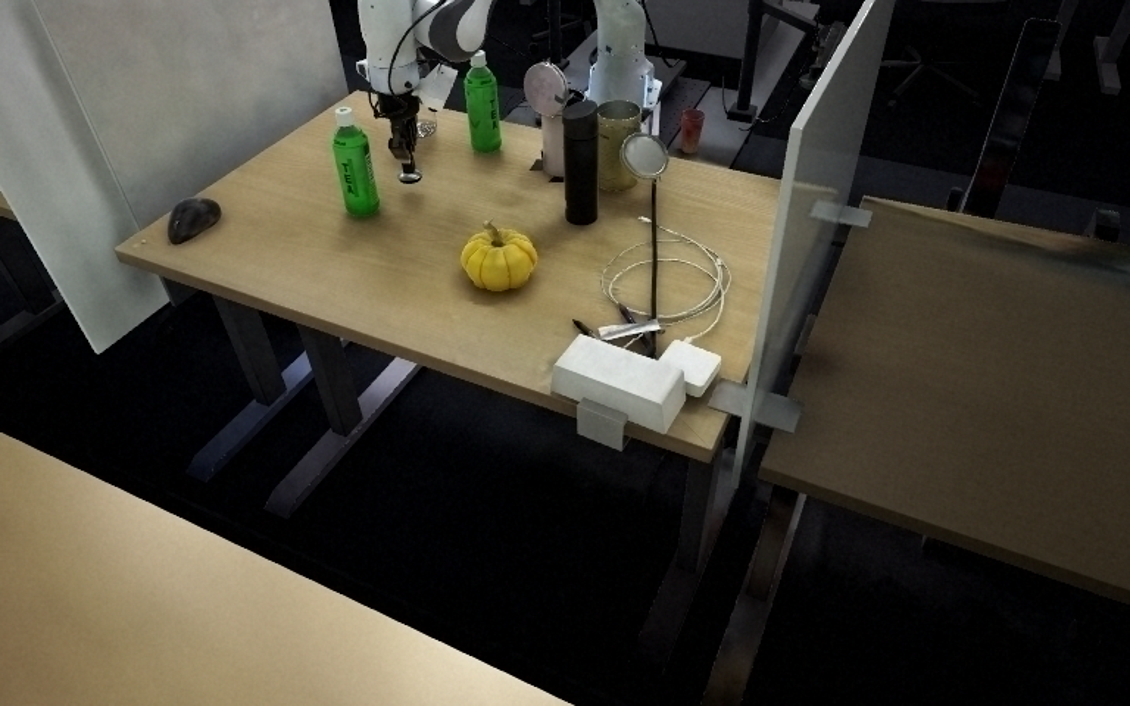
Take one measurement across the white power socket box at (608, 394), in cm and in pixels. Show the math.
True span ≈ 18.8 cm
Edges: (552, 375), (675, 418)
Apparent span = √((675 - 552)² + (418 - 375)²) = 130 px
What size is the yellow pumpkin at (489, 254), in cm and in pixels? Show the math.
True span ≈ 12.1 cm
Edges: (468, 242), (528, 276)
Apparent span = √((528 - 468)² + (276 - 242)²) = 69 px
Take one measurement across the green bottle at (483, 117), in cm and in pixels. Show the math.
True span ≈ 17.9 cm
Edges: (478, 67), (488, 152)
Apparent span = √((488 - 478)² + (152 - 67)²) = 86 px
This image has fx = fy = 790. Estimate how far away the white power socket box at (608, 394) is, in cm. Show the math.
Distance = focal length · true span / apparent span = 790 · 18.8 / 130 = 114.2 cm
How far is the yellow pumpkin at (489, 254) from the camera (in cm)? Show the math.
Distance = focal length · true span / apparent span = 790 · 12.1 / 69 = 138.5 cm
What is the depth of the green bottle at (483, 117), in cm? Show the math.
Distance = focal length · true span / apparent span = 790 · 17.9 / 86 = 164.4 cm
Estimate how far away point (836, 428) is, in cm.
111.0
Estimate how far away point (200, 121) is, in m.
1.619
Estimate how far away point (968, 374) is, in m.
1.184
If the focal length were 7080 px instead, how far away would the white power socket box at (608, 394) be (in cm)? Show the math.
Distance = focal length · true span / apparent span = 7080 · 18.8 / 130 = 1023.9 cm
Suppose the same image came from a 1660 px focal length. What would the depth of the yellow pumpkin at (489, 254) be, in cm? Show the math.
Distance = focal length · true span / apparent span = 1660 · 12.1 / 69 = 291.1 cm
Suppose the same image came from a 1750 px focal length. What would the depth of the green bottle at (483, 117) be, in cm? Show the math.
Distance = focal length · true span / apparent span = 1750 · 17.9 / 86 = 364.2 cm
